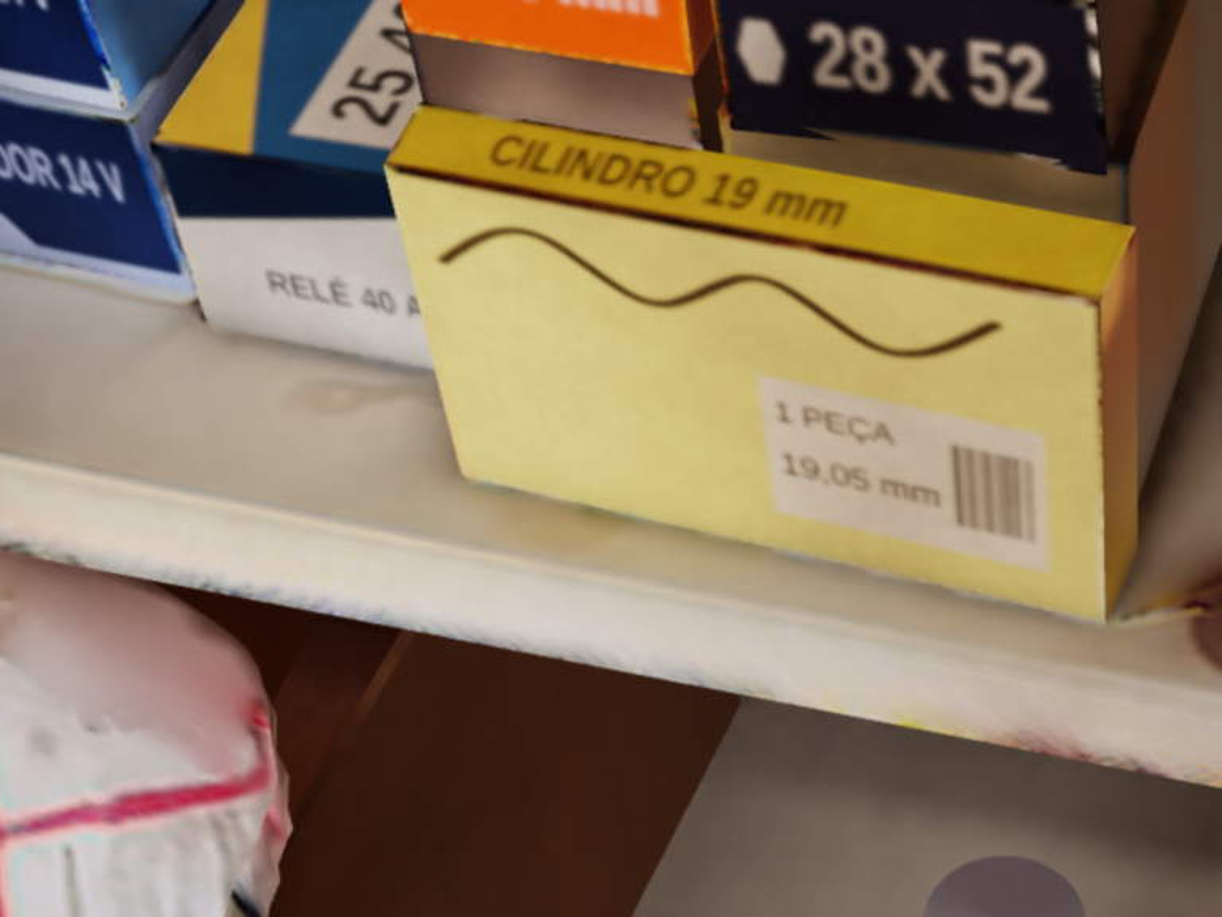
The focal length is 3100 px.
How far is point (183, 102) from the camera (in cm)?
67.7
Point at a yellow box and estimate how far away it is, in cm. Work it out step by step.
Pixel: (1009, 394)
Opposite edges: (417, 297), (1137, 428)
Apparent size = √((1137 - 417)² + (428 - 297)²) = 732 px
Real size ≈ 14.5 cm
Depth = focal length · real size / apparent size = 3100 · 14.5 / 732 = 61.4 cm
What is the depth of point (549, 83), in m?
0.597
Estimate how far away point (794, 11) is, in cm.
55.9
